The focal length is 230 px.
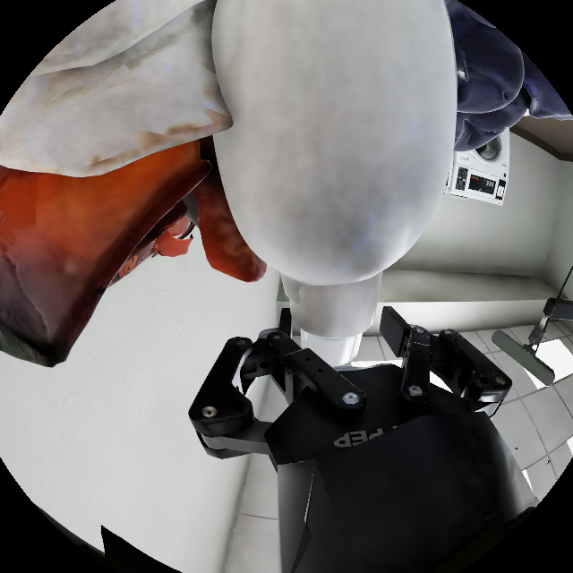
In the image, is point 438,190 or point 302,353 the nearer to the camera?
point 438,190

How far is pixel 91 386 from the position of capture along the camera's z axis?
252mm

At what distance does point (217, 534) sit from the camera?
527mm

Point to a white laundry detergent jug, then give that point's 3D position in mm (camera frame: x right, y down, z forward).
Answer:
(334, 207), at (14, -24, 65)

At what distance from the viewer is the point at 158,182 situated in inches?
3.48

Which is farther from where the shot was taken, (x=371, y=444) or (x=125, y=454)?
(x=125, y=454)

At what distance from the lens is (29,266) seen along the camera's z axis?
64 mm

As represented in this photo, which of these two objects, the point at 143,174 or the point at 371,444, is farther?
the point at 143,174

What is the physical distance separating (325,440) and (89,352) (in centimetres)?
38.6

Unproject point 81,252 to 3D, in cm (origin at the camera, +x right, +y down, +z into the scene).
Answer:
(-10.0, -1.7, 8.0)

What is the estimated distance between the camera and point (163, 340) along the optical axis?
0.473 metres

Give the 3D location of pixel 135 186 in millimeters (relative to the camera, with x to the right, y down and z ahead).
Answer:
(-71, -47, 84)

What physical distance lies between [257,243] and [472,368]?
12.3 cm

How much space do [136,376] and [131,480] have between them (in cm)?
23.7

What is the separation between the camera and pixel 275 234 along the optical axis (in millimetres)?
86

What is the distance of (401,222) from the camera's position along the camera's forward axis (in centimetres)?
7.1

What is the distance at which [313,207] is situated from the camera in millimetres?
67

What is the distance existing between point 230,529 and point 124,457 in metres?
0.963
